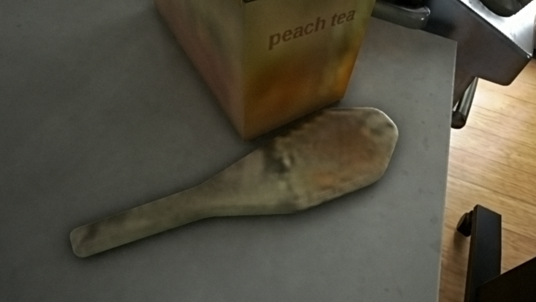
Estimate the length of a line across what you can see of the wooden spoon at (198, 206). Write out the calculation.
True size ≈ 16.4 cm
Endpoints: (76, 255), (396, 127)
Size in the image = √((396 − 76)² + (255 − 127)²) = 345 px
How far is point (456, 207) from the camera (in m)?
1.21
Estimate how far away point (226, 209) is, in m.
0.16
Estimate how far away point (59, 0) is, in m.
0.25
